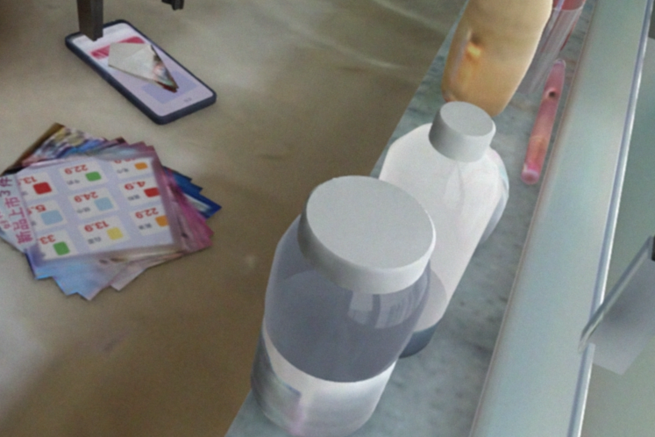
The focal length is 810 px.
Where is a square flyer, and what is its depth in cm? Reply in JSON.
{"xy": [88, 211], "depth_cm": 69.7}
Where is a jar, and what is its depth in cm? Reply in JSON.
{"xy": [333, 368], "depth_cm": 36.0}
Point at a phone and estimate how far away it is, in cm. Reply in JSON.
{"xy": [165, 111], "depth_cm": 80.2}
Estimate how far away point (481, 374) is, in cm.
46.5
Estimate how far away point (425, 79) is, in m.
0.659
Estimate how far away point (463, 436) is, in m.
0.433
